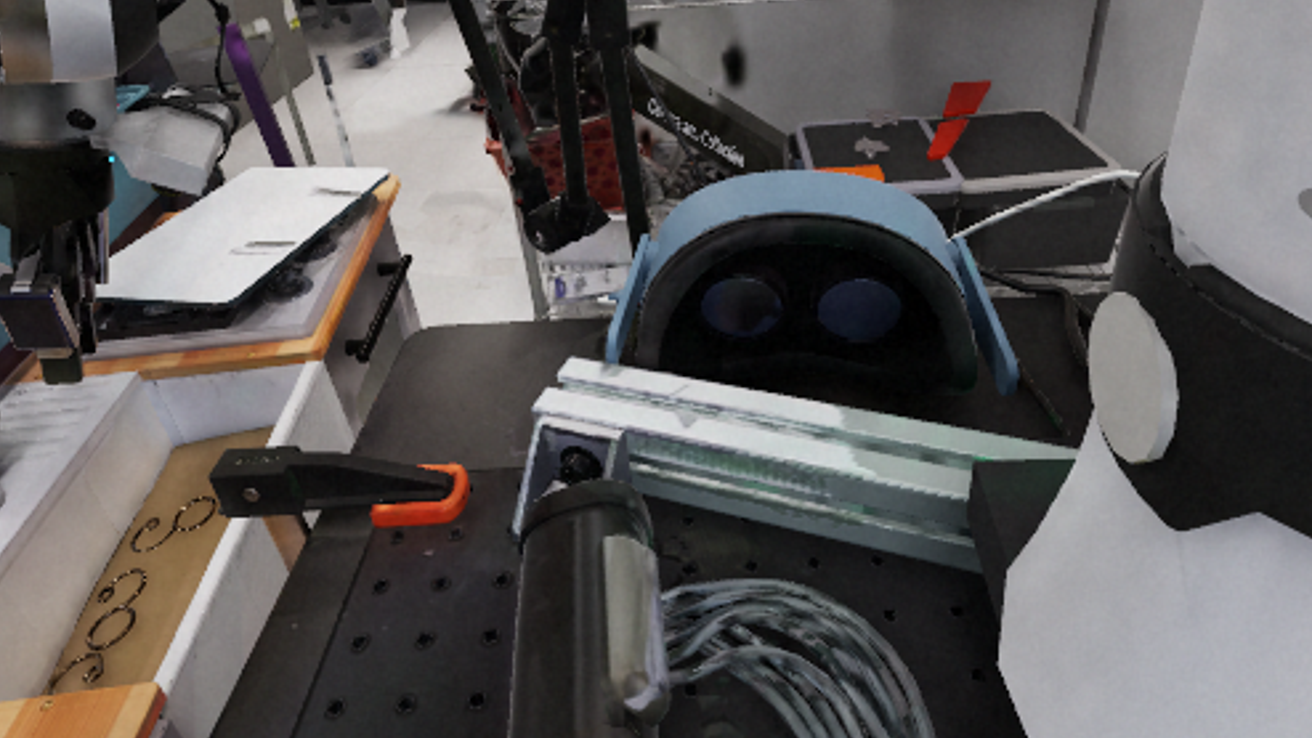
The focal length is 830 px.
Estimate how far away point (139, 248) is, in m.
0.877
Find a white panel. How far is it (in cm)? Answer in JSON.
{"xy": [171, 272], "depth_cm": 82.5}
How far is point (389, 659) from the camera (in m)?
0.311
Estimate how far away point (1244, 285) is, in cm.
14.0
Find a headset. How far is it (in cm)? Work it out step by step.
Pixel: (904, 322)
Edge pixels: (629, 268), (985, 289)
Size in pixels = √((985 - 629)² + (289 - 268)²) = 357 px
Physical size ≈ 17.5 cm
Distance from the camera = focal length · physical size / size in pixels = 830 · 17.5 / 357 = 40.7 cm
